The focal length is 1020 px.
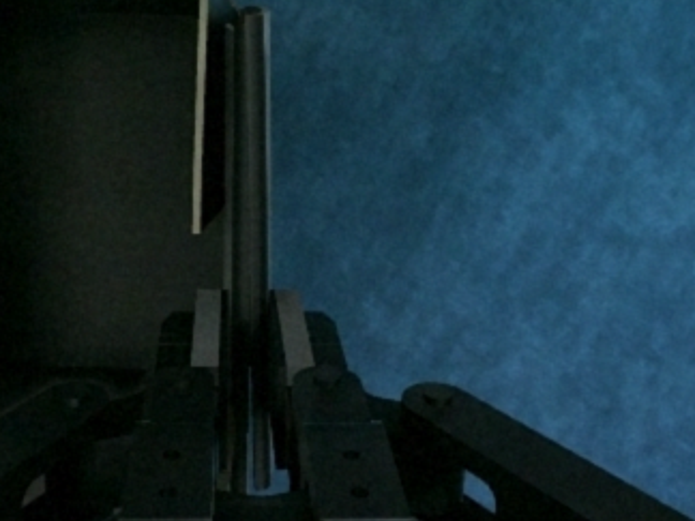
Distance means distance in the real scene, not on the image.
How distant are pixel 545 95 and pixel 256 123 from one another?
0.449 ft

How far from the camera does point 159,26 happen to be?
0.274 metres

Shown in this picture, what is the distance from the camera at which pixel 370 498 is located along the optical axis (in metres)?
0.139

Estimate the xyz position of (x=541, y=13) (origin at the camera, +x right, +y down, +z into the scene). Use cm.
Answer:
(5.5, -7.1, 30.2)

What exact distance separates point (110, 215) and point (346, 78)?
7.9cm

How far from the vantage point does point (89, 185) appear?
0.923 ft

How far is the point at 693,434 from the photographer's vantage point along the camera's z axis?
0.335 meters

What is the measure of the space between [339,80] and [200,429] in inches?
6.49

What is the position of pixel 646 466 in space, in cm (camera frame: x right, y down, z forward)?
(9.2, 6.4, 33.5)

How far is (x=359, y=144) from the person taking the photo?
0.987 ft

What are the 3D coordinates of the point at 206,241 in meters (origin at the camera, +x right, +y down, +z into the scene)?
(-0.040, -0.005, 0.286)

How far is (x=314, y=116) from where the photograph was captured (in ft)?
0.975

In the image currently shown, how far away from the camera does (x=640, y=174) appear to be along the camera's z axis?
0.316m

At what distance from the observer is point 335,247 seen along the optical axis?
306 mm

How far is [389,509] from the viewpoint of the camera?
13.8cm
